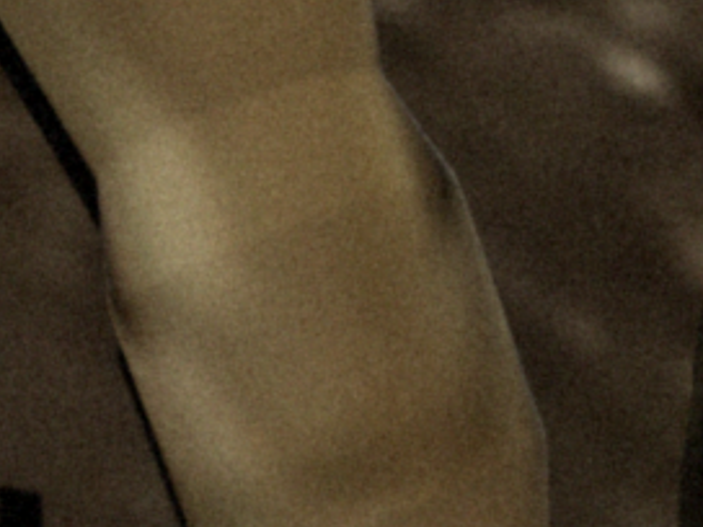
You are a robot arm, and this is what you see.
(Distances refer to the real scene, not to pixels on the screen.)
What is the direct line distance between point (122, 251) and point (357, 246)?
Answer: 2.1 centimeters
Tell me the distance from the viewpoint to point (135, 226).
Answer: 13.0 centimeters
How far away from the viewer does point (122, 251) sit?
Answer: 13.2 centimeters
